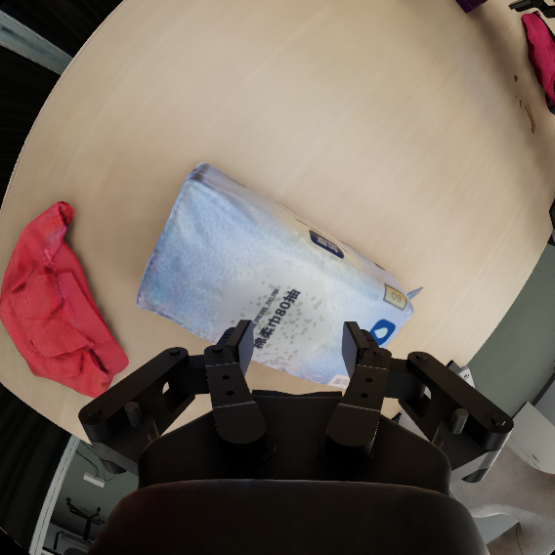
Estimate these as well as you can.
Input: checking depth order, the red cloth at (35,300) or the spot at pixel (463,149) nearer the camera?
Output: The red cloth at (35,300)
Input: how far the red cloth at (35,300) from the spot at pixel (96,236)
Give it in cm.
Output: 9.8 cm
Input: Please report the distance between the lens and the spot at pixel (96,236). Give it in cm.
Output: 21.9 cm
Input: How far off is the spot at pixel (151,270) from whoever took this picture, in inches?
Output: 6.7 in
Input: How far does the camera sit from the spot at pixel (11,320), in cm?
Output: 20.3 cm
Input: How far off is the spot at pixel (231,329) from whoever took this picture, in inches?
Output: 5.8 in
